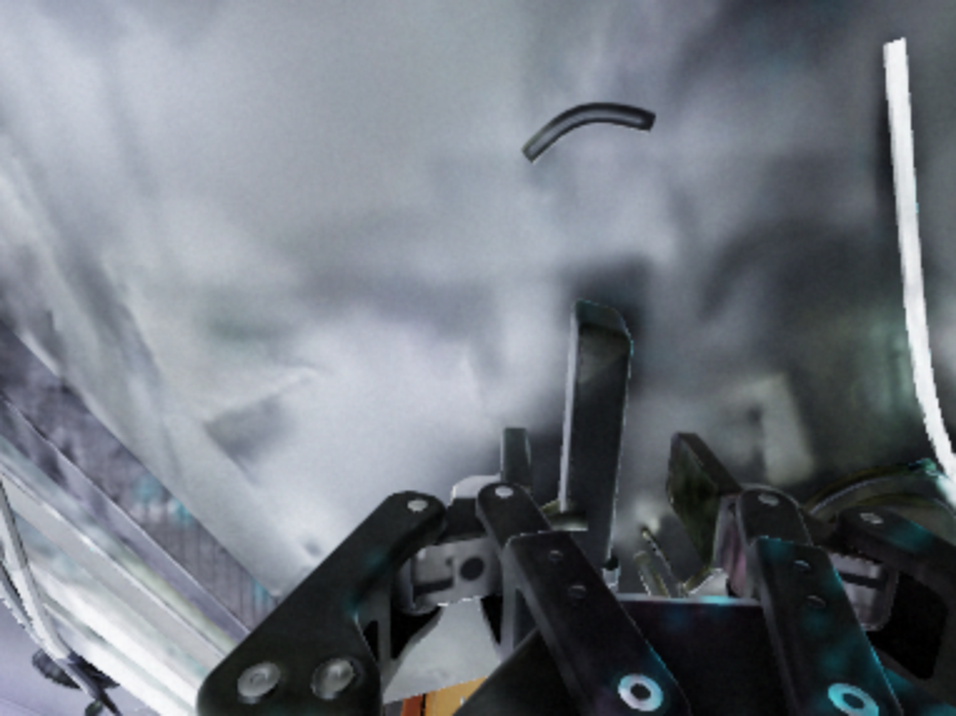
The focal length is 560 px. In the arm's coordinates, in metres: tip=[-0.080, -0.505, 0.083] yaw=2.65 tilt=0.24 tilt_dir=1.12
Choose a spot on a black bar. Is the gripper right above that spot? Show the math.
Black bar: at (599, 474)
Going straight down, the gripper lands at: (589, 429)
Gap right in the picture ~ 0.006 m
Gap up in the picture ~ -0.020 m
Picture right, in the arm's axes = (cos(yaw), sin(yaw)) = (cos(2.65), sin(2.65)) = (-0.882, 0.472)
Picture up, in the arm's axes = (-sin(yaw), cos(yaw)) = (-0.472, -0.882)
Move = gap right * picture right + gap up * picture up = 0.006 * (-0.882, 0.472) + (-0.020) * (-0.472, -0.882) = (0.004, 0.020) m
Goal = tip + move = (-0.080, -0.505) + (0.004, 0.020) = (-0.076, -0.485) m
Distance to move = sqrt(0.004**2 + 0.020**2) = 0.02040 m
Lined up (within 0.02 m)? 0.02040 >= 0.02, so no
